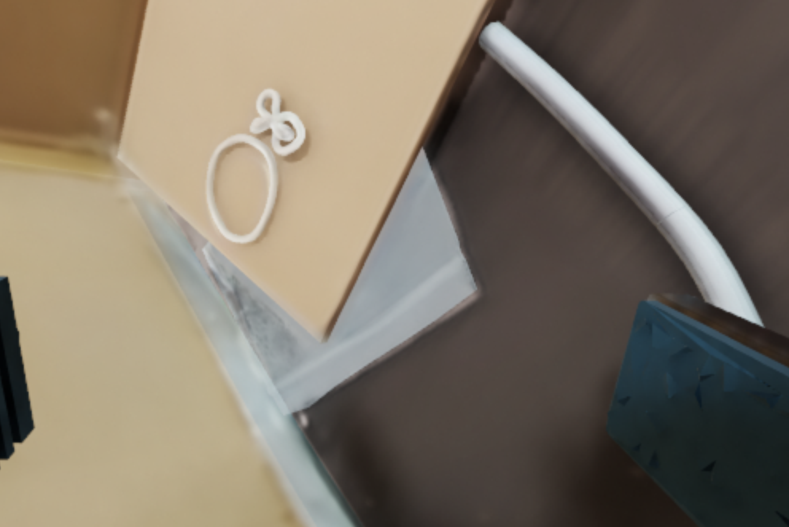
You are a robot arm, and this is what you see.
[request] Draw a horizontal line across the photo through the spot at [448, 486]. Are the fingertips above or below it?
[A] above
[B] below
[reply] A
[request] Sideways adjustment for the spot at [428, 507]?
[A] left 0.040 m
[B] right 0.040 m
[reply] B
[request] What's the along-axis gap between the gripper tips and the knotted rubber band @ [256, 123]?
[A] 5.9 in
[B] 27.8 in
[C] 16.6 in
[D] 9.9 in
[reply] A
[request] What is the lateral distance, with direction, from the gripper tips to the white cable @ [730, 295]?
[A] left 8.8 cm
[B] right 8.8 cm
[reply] B
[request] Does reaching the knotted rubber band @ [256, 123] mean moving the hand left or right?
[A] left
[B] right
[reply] A
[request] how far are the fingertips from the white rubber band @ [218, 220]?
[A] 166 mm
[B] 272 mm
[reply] A
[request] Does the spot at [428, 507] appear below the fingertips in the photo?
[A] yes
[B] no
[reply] A
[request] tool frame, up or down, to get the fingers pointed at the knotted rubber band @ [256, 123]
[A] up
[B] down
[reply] A
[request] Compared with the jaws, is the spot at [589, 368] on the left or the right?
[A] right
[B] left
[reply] A
